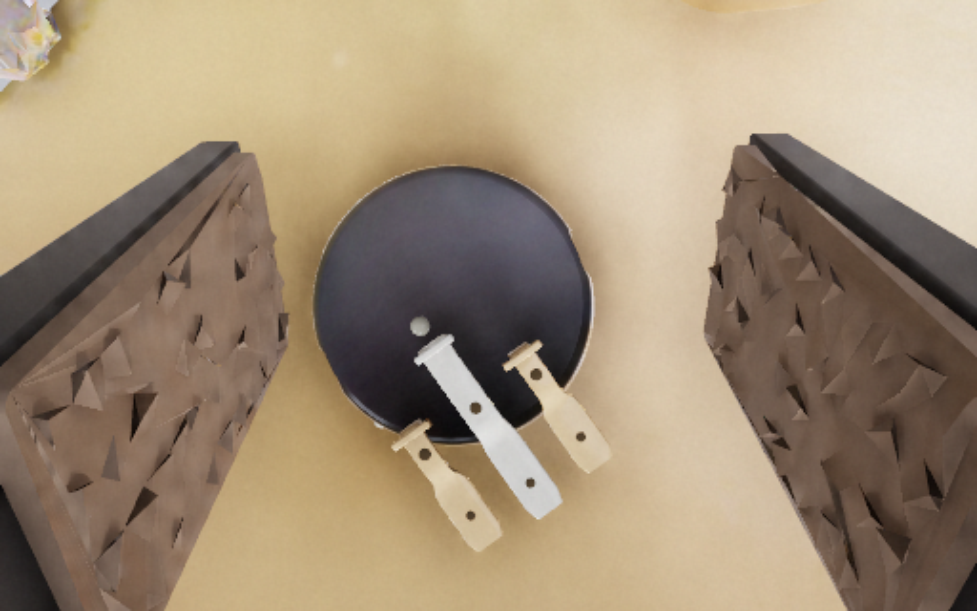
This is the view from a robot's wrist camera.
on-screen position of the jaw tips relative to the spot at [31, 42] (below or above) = below
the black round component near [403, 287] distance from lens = 8.9 cm
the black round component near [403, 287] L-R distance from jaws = left by 1.2 cm
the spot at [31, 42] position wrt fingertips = left by 6.7 cm, then up by 1.8 cm, then forward by 3.1 cm
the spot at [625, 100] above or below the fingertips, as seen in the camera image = above
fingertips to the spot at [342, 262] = 2.2 cm
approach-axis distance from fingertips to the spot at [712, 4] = 1.1 cm
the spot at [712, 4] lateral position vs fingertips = right by 2.5 cm
